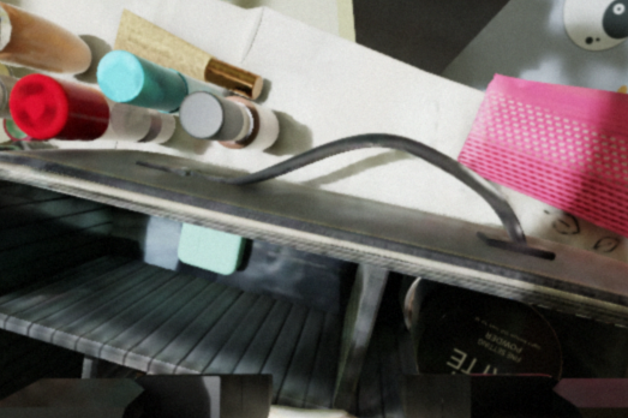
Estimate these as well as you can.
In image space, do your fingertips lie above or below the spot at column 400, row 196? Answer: Below.
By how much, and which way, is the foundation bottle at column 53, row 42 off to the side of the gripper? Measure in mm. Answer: Left: 208 millimetres.
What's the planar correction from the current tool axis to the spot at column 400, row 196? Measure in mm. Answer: Right: 61 millimetres, up: 101 millimetres.
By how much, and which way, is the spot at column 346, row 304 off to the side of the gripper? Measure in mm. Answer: Right: 16 millimetres.
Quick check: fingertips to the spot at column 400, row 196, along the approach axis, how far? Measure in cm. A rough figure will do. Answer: 14 centimetres.
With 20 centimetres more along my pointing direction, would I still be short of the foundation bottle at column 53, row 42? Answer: No.
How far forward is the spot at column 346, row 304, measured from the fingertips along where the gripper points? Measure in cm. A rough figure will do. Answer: 16 centimetres.
